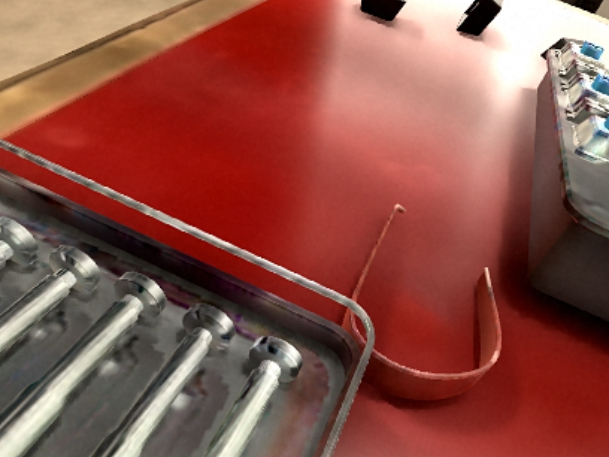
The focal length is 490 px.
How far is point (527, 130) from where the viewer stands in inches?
6.43

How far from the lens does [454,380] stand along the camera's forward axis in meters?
0.074

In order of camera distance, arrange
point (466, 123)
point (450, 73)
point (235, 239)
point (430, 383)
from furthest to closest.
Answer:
point (450, 73) → point (466, 123) → point (235, 239) → point (430, 383)

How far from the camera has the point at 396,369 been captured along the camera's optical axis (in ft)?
0.239

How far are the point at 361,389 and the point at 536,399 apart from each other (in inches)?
1.28

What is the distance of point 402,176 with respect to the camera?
0.411 feet

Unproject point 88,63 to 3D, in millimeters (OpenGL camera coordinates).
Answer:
(-54, 41, -130)

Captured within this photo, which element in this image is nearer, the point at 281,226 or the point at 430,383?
the point at 430,383

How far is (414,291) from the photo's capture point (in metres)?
0.096

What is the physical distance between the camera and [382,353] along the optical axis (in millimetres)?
83

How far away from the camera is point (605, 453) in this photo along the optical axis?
0.078m

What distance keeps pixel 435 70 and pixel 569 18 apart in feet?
0.532

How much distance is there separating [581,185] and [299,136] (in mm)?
66

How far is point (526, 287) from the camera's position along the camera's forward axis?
4.12 inches

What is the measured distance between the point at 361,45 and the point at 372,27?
0.021 meters

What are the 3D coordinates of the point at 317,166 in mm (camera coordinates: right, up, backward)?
(3, 15, -120)

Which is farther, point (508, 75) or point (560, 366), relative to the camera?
point (508, 75)
